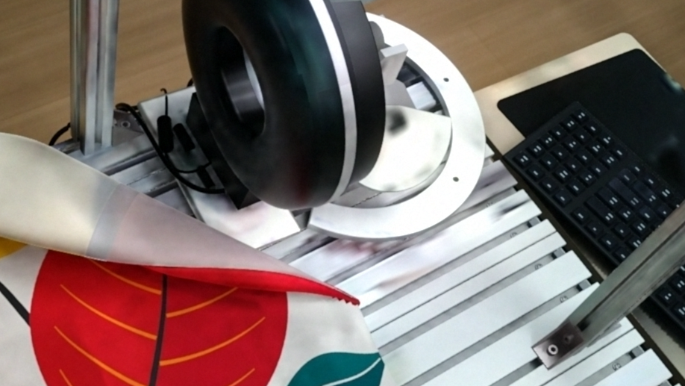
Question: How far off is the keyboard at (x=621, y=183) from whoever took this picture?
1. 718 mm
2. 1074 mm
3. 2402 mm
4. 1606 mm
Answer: 2. 1074 mm

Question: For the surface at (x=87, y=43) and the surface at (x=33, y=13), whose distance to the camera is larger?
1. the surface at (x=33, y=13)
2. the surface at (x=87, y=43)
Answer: 1. the surface at (x=33, y=13)

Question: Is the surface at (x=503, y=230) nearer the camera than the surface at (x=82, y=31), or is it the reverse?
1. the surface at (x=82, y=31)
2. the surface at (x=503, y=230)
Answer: 1. the surface at (x=82, y=31)

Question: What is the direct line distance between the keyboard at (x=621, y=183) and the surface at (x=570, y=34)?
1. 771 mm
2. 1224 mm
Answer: 2. 1224 mm

